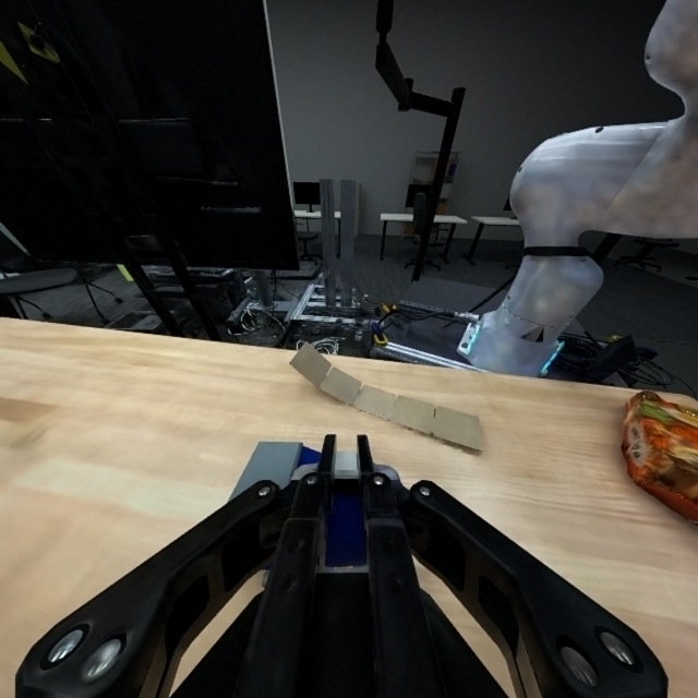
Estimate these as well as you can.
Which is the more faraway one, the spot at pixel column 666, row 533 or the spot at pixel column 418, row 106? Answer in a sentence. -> The spot at pixel column 418, row 106 is more distant.
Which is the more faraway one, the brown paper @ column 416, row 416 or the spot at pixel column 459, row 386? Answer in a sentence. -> The spot at pixel column 459, row 386 is more distant.
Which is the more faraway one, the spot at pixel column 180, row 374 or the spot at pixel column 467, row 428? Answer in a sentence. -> The spot at pixel column 180, row 374 is more distant.
